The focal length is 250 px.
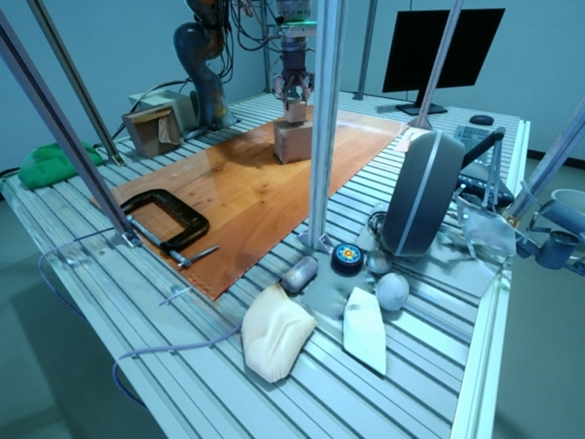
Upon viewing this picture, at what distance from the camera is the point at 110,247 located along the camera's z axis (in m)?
0.62

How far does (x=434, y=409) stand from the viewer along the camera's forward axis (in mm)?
352

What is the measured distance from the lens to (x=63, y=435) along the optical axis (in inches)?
35.92

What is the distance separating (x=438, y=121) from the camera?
49.00 inches

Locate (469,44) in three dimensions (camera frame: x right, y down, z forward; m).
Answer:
(0.860, -0.853, 1.197)

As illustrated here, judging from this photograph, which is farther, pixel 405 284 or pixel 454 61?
pixel 454 61

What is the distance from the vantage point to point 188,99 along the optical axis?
1093 millimetres

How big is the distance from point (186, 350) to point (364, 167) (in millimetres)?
771

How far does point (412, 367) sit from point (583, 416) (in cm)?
115.3

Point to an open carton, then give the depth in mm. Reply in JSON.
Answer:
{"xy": [156, 126], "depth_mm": 956}

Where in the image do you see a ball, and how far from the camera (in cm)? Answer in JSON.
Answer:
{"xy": [389, 297], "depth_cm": 43.3}

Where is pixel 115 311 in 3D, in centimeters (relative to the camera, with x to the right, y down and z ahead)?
(-34.5, 17.8, 47.9)

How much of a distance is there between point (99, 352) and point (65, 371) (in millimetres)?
132

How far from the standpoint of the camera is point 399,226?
0.44m

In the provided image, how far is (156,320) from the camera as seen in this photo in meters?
0.46

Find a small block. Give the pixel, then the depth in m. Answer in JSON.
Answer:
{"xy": [299, 105], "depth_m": 0.823}

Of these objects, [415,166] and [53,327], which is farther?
[53,327]

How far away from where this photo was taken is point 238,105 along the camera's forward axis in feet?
4.98

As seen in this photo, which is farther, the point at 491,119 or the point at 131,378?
the point at 491,119

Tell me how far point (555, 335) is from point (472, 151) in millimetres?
1347
